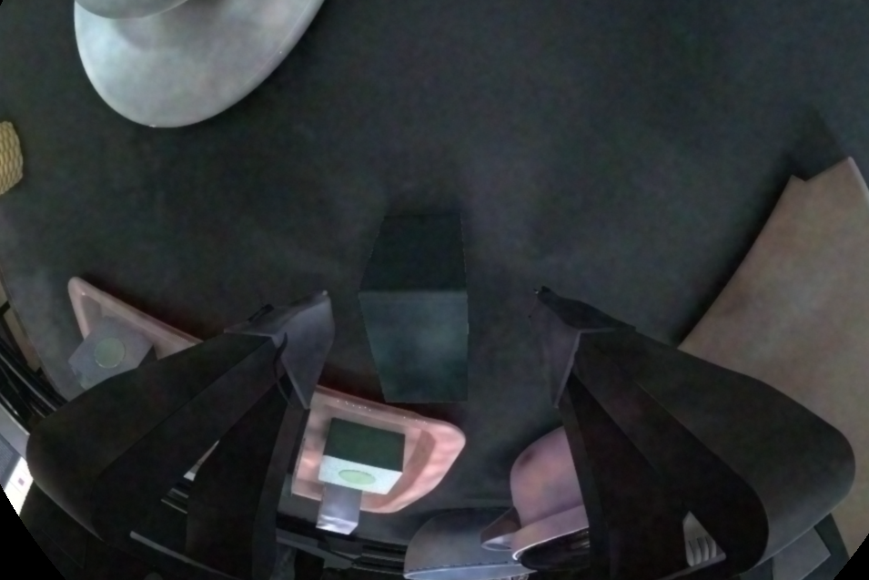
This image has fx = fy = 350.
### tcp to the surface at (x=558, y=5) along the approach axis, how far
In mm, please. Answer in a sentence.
Along the tool axis, the surface at (x=558, y=5) sits beyond the tool tip by 26 mm.

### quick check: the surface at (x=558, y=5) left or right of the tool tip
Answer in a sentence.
With the gripper as reference, the surface at (x=558, y=5) sits to the right.

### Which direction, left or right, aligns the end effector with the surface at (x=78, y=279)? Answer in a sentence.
With respect to the fingers, the surface at (x=78, y=279) is located on the left.

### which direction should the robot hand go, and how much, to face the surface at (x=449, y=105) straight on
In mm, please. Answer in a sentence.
Getting the TCP in line with the surface at (x=449, y=105) takes 5 mm to the right and 48 mm up.

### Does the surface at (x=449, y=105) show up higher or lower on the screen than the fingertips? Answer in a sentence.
In the image, the surface at (x=449, y=105) appears higher than the fingertips.

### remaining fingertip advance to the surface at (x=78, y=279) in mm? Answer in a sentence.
In the gripper's forward direction, the gap from the tips to the surface at (x=78, y=279) measures 12 mm.

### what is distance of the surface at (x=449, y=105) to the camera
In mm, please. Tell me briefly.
The surface at (x=449, y=105) is at a depth of 82 mm.

